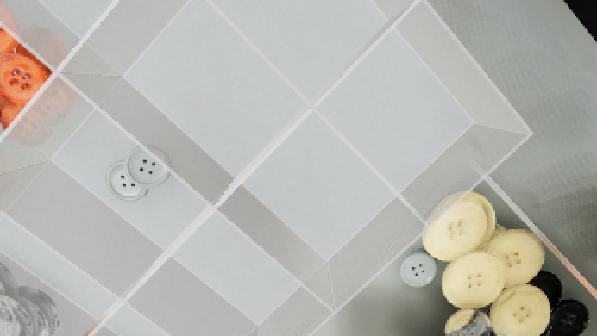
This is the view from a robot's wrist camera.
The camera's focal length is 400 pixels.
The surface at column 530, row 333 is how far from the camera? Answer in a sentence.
Judging by eye, the surface at column 530, row 333 is 0.175 m from the camera.
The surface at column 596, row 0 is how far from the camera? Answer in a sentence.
Judging by eye, the surface at column 596, row 0 is 0.806 m from the camera.
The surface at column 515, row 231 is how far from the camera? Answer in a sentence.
Judging by eye, the surface at column 515, row 231 is 0.171 m from the camera.
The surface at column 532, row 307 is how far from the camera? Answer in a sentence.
Judging by eye, the surface at column 532, row 307 is 0.175 m from the camera.
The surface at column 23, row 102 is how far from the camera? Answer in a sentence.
Judging by eye, the surface at column 23, row 102 is 0.157 m from the camera.
